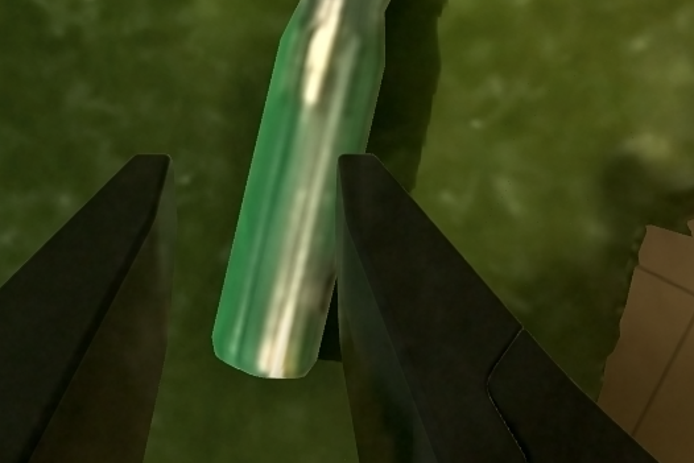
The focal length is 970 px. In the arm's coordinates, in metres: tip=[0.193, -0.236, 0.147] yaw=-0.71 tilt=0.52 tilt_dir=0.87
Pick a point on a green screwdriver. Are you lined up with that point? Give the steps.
Green screwdriver: pixel (263, 322)
Where the gripper would land: (270, 132)
Error right in the picture ≈ -0.001 m
Error up in the picture ≈ -0.037 m
Picture right, in the arm's axes = (cos(yaw), sin(yaw)) = (cos(-0.71), sin(-0.71)) = (0.758, -0.652)
Picture up, in the arm's axes = (-sin(yaw), cos(yaw)) = (0.652, 0.758)
Move = error right × picture right + error up × picture up = -0.001 × (0.758, -0.652) + (-0.037) × (0.652, 0.758) = (-0.025, -0.027) m
New position = tip + move = (0.193, -0.236) + (-0.025, -0.027) = (0.168, -0.263) m
Length of the move = √((-0.025)² + (-0.027)²) = 0.037 m
Lined up (within 0.02 m)? 0.037 ≥ 0.02, so no
